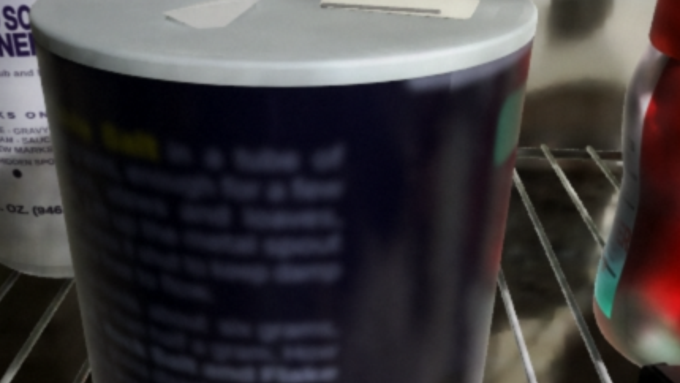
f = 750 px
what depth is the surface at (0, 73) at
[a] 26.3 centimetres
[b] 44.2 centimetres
[a] 26.3 centimetres
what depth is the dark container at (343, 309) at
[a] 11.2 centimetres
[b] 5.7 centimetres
[a] 11.2 centimetres
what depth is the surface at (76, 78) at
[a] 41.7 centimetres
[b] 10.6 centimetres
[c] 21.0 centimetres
[b] 10.6 centimetres
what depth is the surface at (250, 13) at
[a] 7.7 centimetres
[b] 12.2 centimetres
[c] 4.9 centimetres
[b] 12.2 centimetres
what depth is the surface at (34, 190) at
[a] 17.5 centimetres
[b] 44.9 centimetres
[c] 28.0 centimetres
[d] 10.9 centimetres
[c] 28.0 centimetres
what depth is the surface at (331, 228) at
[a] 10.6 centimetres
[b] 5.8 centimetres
[a] 10.6 centimetres
